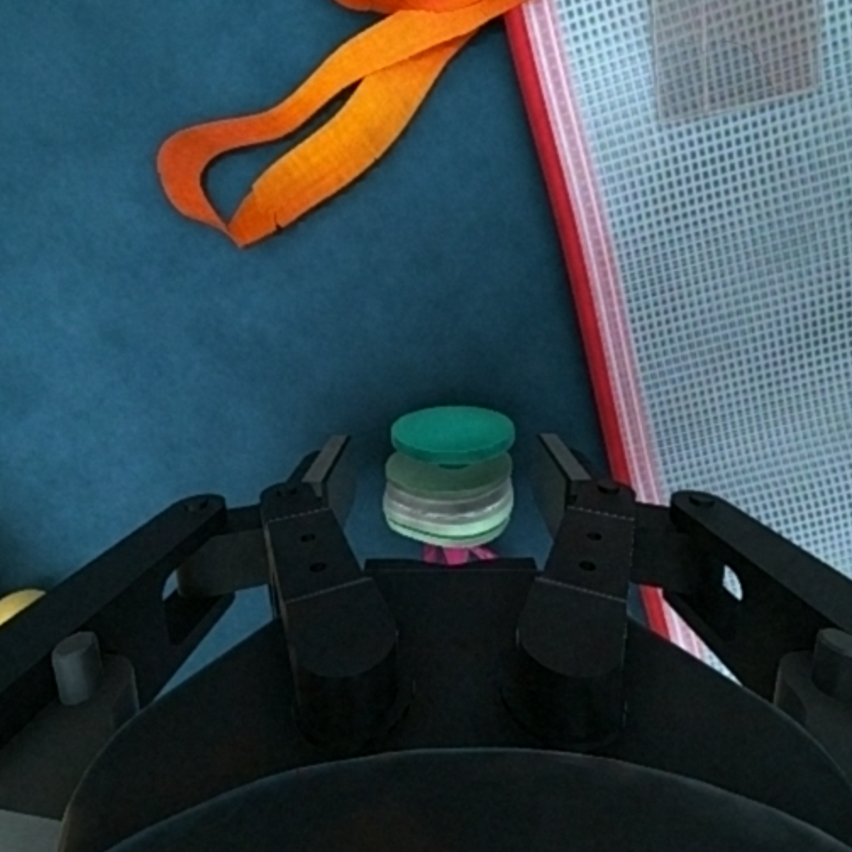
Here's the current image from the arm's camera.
How far would the fingers have to move in a straight line to touch pixel <669, 163>? Use cm.
~11.8 cm.
